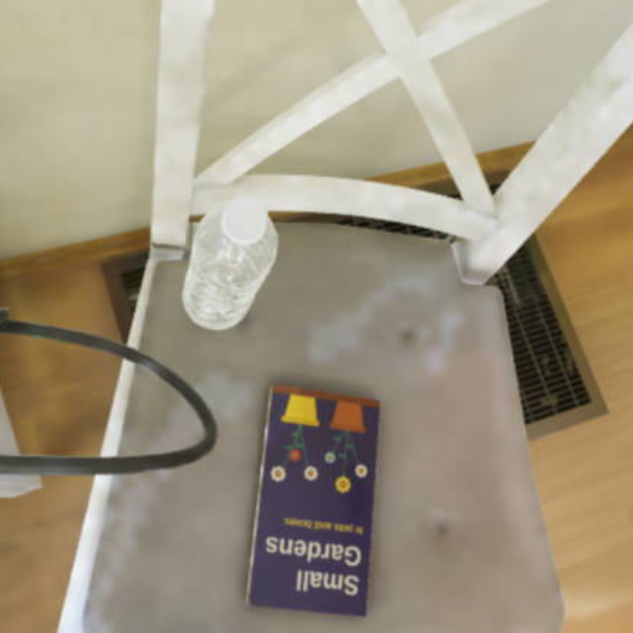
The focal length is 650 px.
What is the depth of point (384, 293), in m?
0.659
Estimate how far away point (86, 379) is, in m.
1.073
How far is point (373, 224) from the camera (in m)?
1.235
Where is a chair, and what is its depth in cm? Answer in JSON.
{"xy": [626, 77], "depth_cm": 46.5}
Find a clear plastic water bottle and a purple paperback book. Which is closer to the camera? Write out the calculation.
Clear plastic water bottle: pixel (228, 290), depth ≈ 50.0 cm
Purple paperback book: pixel (314, 561), depth ≈ 55.6 cm
Compare the depths: 50.0 < 55.6
Closer: clear plastic water bottle
